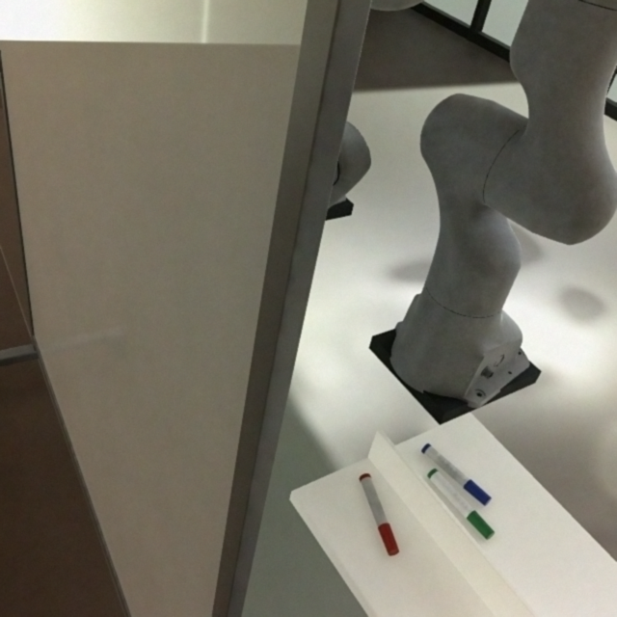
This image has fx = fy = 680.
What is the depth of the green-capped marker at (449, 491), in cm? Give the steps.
Actual size: about 8.6 cm
Edge pixels: (430, 470), (469, 512)
Size in the image = sqrt((469 - 430)^2 + (512 - 470)^2) = 57 px
Distance from the camera = focal length * actual size / size in the image = 680 * 8.6 / 57 = 102.6 cm
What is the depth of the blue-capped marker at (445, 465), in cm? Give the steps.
Actual size: about 8.6 cm
Edge pixels: (423, 446), (465, 482)
Size in the image = sqrt((465 - 423)^2 + (482 - 446)^2) = 55 px
Distance from the camera = focal length * actual size / size in the image = 680 * 8.6 / 55 = 106.3 cm
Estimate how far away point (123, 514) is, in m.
1.189
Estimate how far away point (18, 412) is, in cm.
188.3
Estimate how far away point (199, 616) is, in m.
0.854
